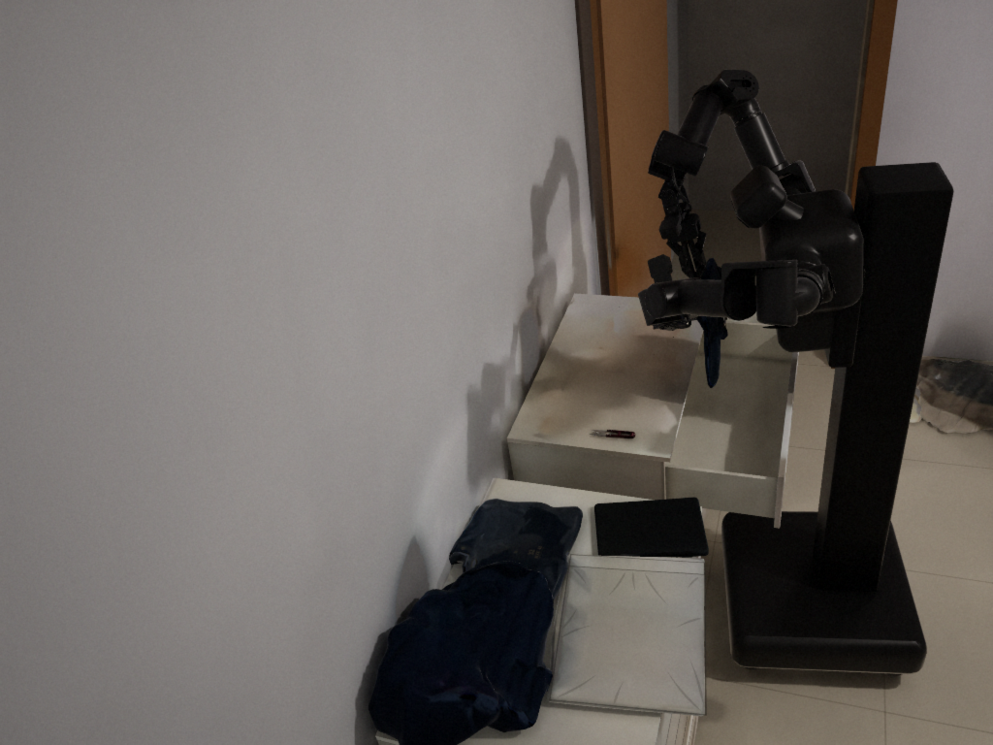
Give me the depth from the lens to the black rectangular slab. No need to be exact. 2.1 metres
